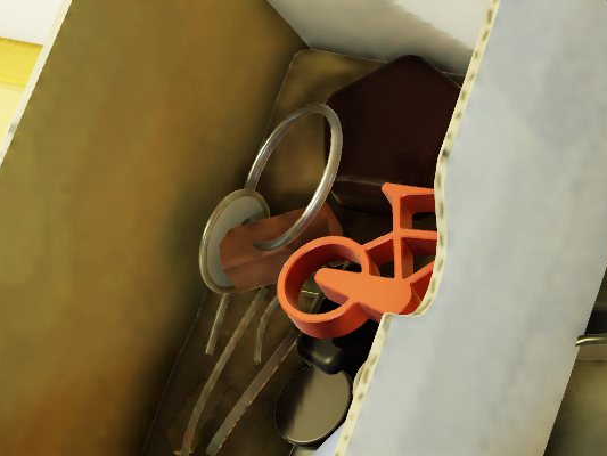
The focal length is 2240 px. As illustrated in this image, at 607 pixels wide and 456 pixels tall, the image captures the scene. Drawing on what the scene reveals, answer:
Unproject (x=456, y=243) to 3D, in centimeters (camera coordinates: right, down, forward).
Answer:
(2.6, 0.3, 38.1)

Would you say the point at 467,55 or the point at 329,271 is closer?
the point at 329,271

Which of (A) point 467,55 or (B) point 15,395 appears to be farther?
(A) point 467,55

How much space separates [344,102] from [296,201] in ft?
0.075

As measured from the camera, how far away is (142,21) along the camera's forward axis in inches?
17.18

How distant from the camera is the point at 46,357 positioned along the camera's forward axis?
0.429 m

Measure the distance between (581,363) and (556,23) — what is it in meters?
0.078

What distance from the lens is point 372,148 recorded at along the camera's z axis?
453mm

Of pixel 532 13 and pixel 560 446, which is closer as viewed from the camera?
pixel 532 13

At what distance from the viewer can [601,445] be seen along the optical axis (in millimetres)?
436

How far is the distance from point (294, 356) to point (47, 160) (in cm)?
6.7

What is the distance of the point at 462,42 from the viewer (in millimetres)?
450

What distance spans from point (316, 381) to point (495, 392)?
1.54 inches

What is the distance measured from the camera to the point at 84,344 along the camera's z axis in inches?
17.27

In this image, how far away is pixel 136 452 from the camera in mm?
460

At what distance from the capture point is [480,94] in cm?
38.0

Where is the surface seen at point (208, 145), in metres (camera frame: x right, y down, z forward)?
(-0.020, -0.017, 0.462)
